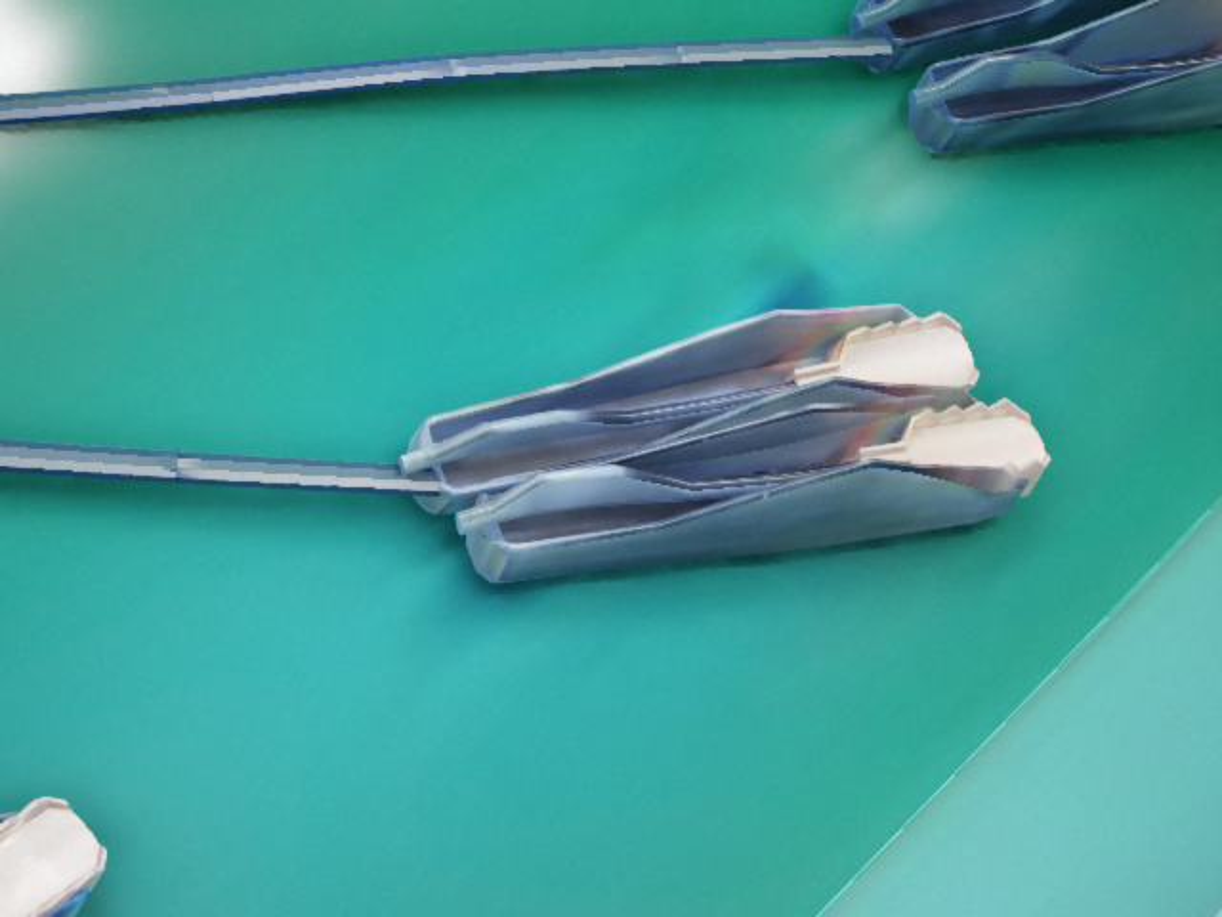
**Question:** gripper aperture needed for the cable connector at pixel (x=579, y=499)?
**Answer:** 46 mm.

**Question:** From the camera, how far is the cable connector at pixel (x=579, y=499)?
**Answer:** 638 mm.

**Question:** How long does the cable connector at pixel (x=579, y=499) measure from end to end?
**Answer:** 119 mm.

